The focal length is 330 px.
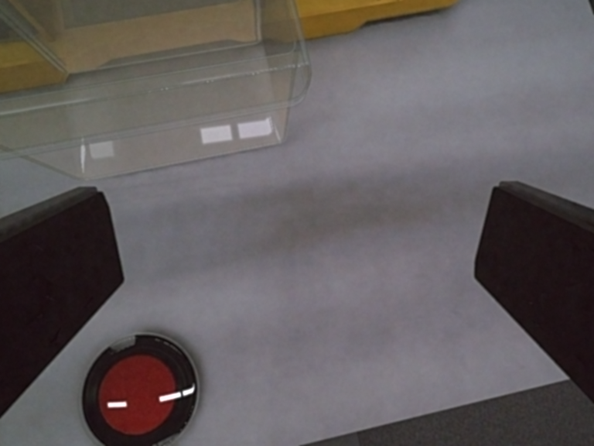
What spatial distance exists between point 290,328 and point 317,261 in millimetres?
42

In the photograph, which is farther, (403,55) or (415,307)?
(403,55)

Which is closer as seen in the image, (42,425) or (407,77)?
(42,425)

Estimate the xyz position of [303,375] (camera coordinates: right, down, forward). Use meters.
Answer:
(0.004, 0.087, 0.187)

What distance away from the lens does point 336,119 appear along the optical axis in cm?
21.3

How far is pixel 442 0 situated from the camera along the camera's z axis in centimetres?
21.2

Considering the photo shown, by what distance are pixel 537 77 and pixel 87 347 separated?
0.334 m

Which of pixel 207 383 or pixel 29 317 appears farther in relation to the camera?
pixel 207 383

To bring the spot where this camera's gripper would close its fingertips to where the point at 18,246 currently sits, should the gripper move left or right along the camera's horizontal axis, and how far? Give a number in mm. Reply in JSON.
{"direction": "left", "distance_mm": 44}

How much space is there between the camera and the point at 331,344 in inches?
7.50

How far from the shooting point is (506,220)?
0.224 feet

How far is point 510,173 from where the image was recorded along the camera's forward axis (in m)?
0.214

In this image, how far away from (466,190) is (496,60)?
9.8 cm

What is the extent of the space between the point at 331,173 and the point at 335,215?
27 millimetres

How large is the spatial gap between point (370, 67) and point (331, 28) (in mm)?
36

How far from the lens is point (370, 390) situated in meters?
0.188

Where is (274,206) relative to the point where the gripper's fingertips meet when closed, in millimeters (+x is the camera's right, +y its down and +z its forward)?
(-14, -13, 123)

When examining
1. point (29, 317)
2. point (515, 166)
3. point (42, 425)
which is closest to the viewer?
point (29, 317)

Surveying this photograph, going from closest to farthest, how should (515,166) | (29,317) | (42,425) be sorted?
1. (29,317)
2. (42,425)
3. (515,166)

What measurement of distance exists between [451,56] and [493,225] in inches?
7.89

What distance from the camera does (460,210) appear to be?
0.683 ft

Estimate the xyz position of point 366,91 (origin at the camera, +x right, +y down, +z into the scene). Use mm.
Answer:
(46, -87, 217)

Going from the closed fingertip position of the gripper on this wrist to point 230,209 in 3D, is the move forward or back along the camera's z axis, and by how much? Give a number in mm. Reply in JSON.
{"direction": "forward", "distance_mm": 121}

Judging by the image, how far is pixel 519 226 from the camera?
0.212 feet

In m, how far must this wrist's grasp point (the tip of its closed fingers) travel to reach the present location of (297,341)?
0.129

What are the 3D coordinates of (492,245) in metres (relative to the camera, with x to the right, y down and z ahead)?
(0.044, 0.005, 0.074)

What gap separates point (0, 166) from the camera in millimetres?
195
